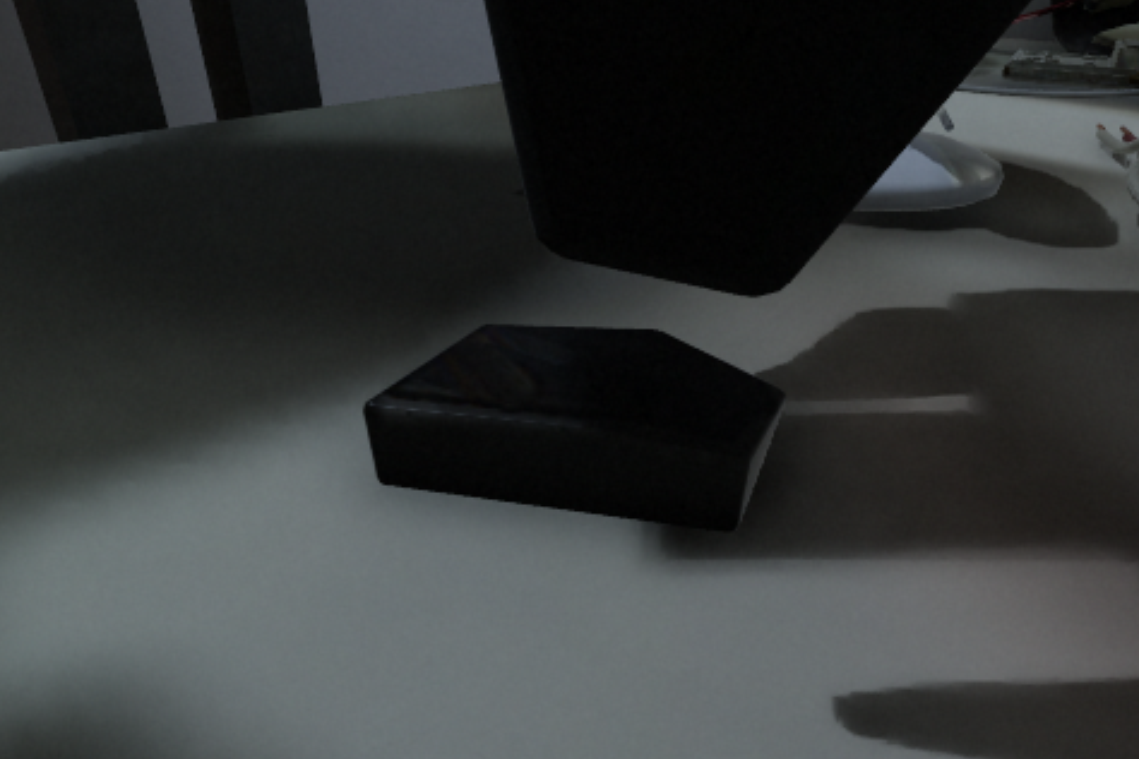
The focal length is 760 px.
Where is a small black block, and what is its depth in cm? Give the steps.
Pixel: (428, 433)
Endpoints: (387, 389), (770, 442)
Size in pixels = √((770 - 387)² + (442 - 389)²) = 387 px
Physical size ≈ 4.0 cm
Distance = focal length · physical size / size in pixels = 760 · 4.0 / 387 = 7.9 cm
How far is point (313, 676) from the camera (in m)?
0.061
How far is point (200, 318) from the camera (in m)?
0.118
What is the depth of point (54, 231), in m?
0.150
